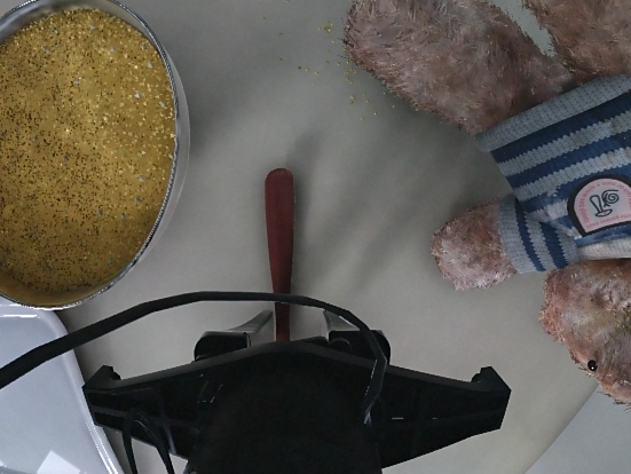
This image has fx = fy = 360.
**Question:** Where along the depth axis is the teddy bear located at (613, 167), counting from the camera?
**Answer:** Somewhere near 10.6 cm.

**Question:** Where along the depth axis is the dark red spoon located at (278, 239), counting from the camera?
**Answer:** Somewhere near 19.7 cm.

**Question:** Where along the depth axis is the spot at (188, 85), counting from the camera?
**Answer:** Somewhere near 18.1 cm.

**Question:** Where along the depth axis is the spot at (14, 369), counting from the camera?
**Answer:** Somewhere near 4.3 cm.

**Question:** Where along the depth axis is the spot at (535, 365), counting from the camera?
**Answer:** Somewhere near 25.3 cm.

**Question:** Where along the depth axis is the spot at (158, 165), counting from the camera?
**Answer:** Somewhere near 13.6 cm.

